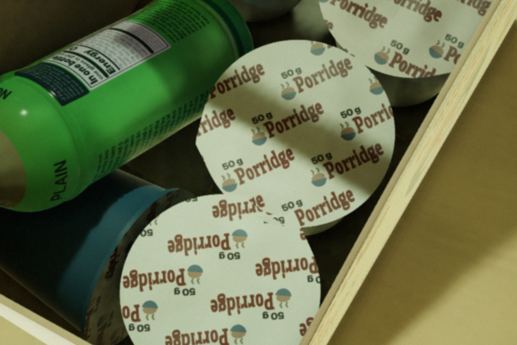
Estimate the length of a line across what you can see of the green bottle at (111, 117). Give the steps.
Physical size ≈ 6.3 cm
Opposite edges: (67, 45), (135, 157)
Apparent size = √((135 - 67)² + (157 - 45)²) = 131 px
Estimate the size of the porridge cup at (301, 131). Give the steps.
Physical size ≈ 9.5 cm
Opposite edges: (213, 86), (385, 174)
Apparent size = √((385 - 213)² + (174 - 86)²) = 193 px
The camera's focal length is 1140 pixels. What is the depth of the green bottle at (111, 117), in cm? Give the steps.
Depth = focal length · physical size / apparent size = 1140 · 6.3 / 131 = 54.8 cm
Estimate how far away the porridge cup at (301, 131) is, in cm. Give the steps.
Depth = focal length · physical size / apparent size = 1140 · 9.5 / 193 = 56.1 cm
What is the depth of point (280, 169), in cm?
55.2
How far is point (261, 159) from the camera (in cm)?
55.3
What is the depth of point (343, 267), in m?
0.350
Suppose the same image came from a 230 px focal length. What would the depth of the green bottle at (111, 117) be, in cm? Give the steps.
Depth = focal length · physical size / apparent size = 230 · 6.3 / 131 = 11.1 cm
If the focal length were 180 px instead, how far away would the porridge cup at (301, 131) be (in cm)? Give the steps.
Depth = focal length · physical size / apparent size = 180 · 9.5 / 193 = 8.9 cm
